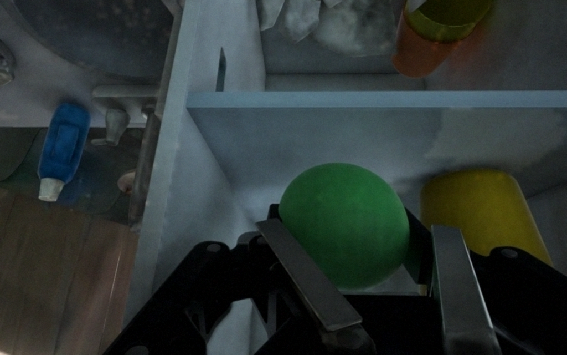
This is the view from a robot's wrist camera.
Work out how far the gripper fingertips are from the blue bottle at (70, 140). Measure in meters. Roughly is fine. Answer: 0.38 metres.
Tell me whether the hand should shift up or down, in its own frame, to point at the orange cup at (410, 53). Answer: Up.
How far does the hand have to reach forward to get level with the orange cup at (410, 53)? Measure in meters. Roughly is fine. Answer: 0.22 metres.
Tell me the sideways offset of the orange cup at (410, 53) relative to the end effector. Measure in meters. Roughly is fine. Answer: Right 0.11 metres.
